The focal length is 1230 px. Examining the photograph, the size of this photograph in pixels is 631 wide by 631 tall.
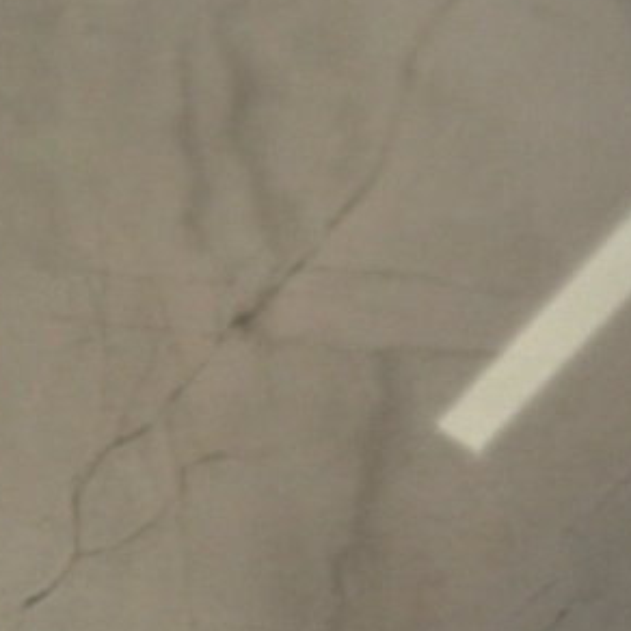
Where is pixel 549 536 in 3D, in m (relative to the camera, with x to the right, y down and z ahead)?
(0.030, 0.028, 0.159)

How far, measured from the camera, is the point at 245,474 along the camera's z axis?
0.153 meters

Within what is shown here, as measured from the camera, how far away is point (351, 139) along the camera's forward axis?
132 mm

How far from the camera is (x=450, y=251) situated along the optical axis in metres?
0.139

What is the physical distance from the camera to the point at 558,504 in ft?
0.513

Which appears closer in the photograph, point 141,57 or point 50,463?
point 141,57

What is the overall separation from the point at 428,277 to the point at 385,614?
0.164ft

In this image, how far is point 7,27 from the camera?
125 millimetres

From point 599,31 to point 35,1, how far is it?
5.8 centimetres

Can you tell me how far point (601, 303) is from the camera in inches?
5.62

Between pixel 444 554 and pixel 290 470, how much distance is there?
24mm

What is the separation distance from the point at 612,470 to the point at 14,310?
0.247ft

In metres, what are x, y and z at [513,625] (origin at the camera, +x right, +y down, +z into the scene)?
(0.026, 0.041, 0.166)

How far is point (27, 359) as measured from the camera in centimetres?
14.4

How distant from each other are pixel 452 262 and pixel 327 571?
0.046 m

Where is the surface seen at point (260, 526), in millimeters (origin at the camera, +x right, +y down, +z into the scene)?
(-7, 27, 156)

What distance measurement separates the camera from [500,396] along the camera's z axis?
0.487 ft

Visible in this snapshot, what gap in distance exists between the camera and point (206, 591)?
0.161 m

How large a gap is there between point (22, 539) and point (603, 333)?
0.077 m
